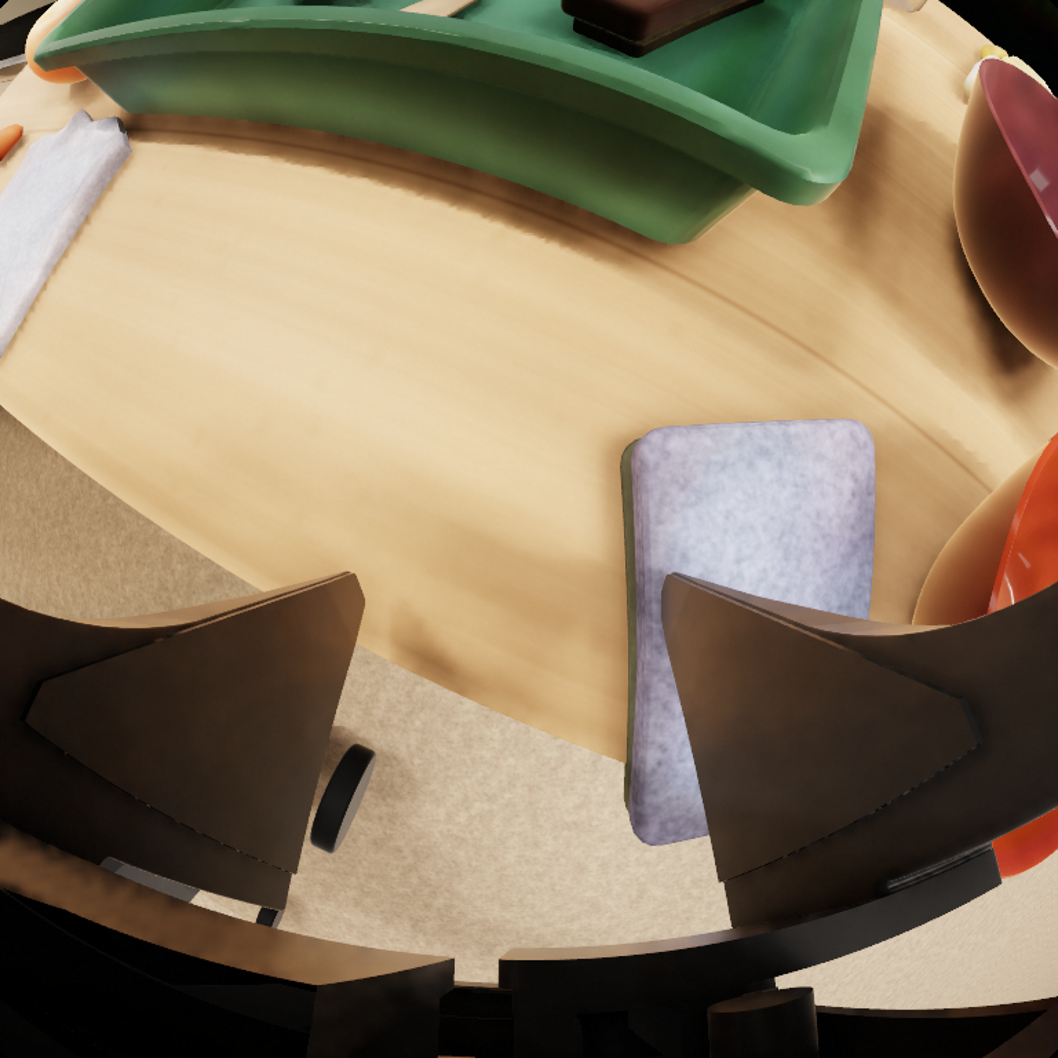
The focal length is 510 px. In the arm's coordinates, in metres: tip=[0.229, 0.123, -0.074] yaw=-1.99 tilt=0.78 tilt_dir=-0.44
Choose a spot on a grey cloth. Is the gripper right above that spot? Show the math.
Grey cloth: at (58, 211)
Going straight down, the gripper lands at: (510, 580)
Error right in the picture ≈ -0.211 m
Error up in the picture ≈ 0.158 m
Picture right, in the arm's axes = (cos(yaw), sin(yaw)) = (cos(-1.99), sin(-1.99)) = (-0.407, -0.913)
Picture up, in the arm's axes = (-sin(yaw), cos(yaw)) = (0.913, -0.407)
Move = error right × picture right + error up × picture up = -0.211 × (-0.407, -0.913) + 0.158 × (0.913, -0.407) = (0.230, 0.128) m
Target = tip + move = (0.229, 0.123) + (0.230, 0.128) = (0.459, 0.251) m
Length of the move = √(0.230² + 0.128²) = 0.263 m
Lined up (within 0.02 m)? 0.263 ≥ 0.02, so no
